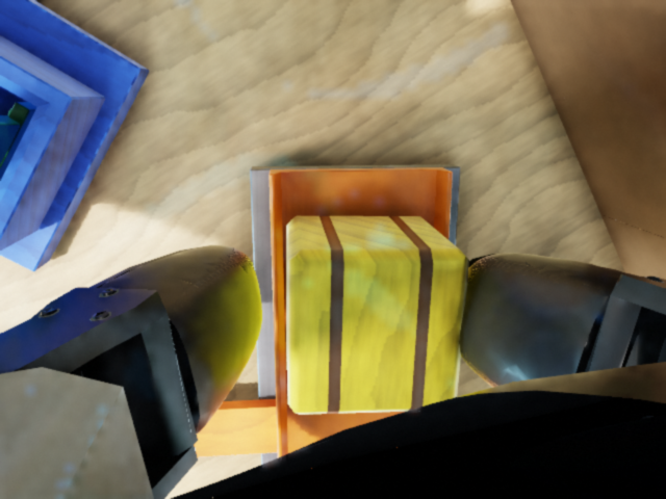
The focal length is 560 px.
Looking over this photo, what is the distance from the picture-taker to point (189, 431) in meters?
0.075

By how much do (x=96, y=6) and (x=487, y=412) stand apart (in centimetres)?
11.3

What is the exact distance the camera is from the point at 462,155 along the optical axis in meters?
0.121

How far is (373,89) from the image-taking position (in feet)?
0.380

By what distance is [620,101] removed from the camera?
0.096 meters

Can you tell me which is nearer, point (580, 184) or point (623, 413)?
point (623, 413)

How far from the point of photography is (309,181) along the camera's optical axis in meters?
0.111

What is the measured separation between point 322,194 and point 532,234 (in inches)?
2.01

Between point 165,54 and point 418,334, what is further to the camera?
point 165,54

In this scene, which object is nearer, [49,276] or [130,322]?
[130,322]

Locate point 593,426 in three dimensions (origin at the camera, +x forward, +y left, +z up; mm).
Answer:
(29, -13, -9)

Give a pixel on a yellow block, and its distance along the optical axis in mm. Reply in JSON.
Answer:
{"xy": [362, 315], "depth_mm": 88}

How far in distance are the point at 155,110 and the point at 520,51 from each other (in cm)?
7.7

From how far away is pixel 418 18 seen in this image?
0.371ft

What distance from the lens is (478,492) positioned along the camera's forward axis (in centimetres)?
2.6

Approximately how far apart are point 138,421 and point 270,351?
52mm

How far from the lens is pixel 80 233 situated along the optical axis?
0.118m

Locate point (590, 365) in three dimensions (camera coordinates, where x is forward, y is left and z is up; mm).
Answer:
(72, -34, -15)
